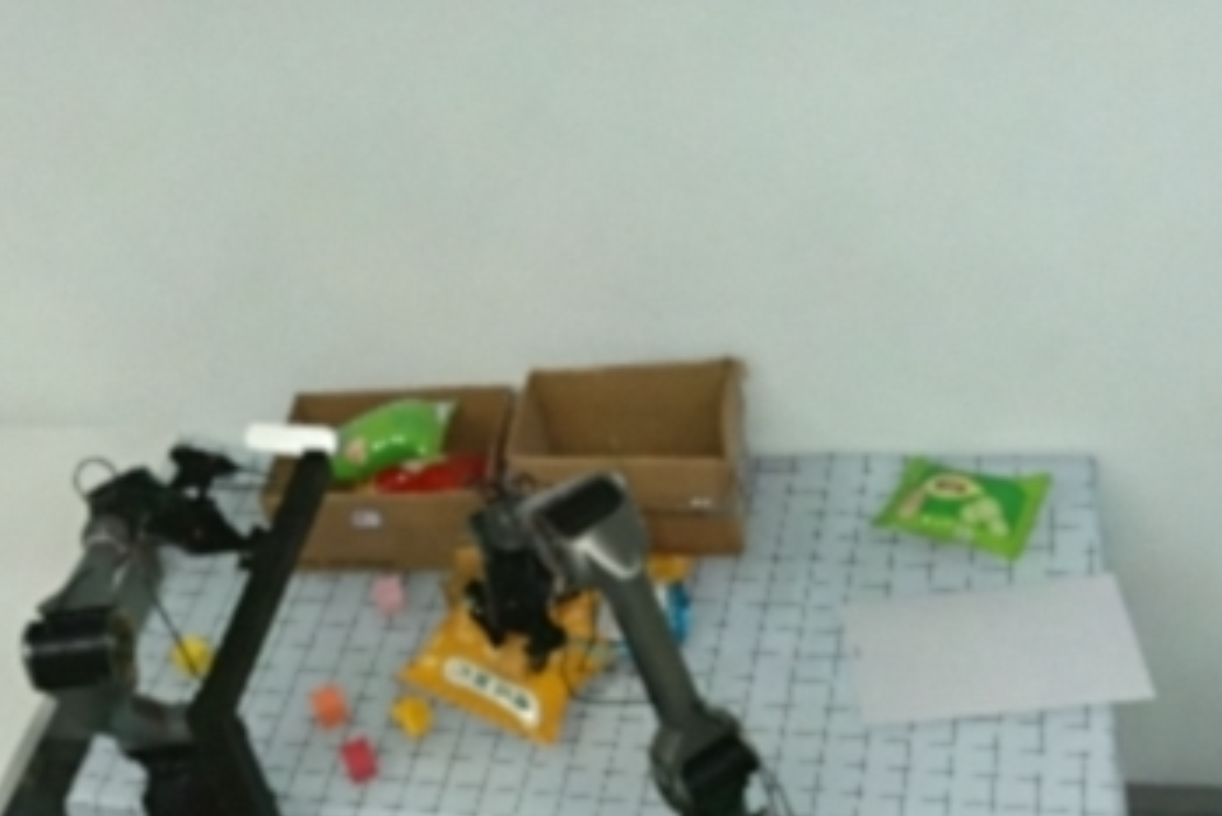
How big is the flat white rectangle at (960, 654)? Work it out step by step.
True size ~ 33.1 cm
Edge pixels: (851, 667), (1133, 635)
Size in pixels = sqrt((1133 - 851)**2 + (667 - 635)**2) = 284 px
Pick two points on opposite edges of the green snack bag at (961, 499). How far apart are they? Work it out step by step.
True size ~ 17.6 cm
Edge pixels: (900, 485), (1036, 518)
Size in pixels = sqrt((1036 - 900)**2 + (518 - 485)**2) = 140 px
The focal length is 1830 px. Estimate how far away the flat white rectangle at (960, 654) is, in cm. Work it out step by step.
Distance = focal length * true size / size in pixels = 1830 * 33.1 / 284 = 213.3 cm
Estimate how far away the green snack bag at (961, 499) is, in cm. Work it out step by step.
Distance = focal length * true size / size in pixels = 1830 * 17.6 / 140 = 230.1 cm
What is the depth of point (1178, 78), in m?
2.006
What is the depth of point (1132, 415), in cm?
233.2
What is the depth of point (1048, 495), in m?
2.351
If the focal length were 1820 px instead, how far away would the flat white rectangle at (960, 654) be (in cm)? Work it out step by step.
Distance = focal length * true size / size in pixels = 1820 * 33.1 / 284 = 212.1 cm
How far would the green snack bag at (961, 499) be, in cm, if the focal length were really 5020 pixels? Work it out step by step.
Distance = focal length * true size / size in pixels = 5020 * 17.6 / 140 = 631.1 cm
